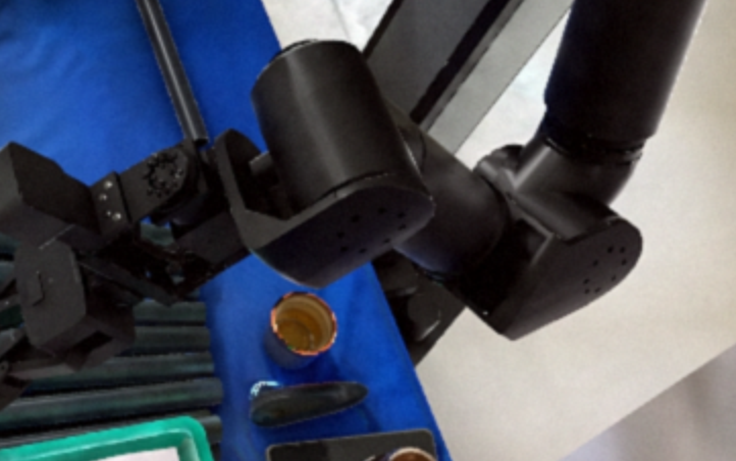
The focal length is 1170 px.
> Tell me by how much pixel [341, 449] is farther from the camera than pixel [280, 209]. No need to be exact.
approx. 37 cm
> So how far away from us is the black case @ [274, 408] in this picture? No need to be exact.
approx. 107 cm
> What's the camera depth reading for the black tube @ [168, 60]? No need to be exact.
approx. 122 cm
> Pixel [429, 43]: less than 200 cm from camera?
yes
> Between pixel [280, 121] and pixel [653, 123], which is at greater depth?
pixel [653, 123]
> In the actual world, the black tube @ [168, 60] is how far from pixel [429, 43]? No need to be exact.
approx. 30 cm
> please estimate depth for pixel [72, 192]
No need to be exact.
approx. 67 cm
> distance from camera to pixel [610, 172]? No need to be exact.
approx. 87 cm
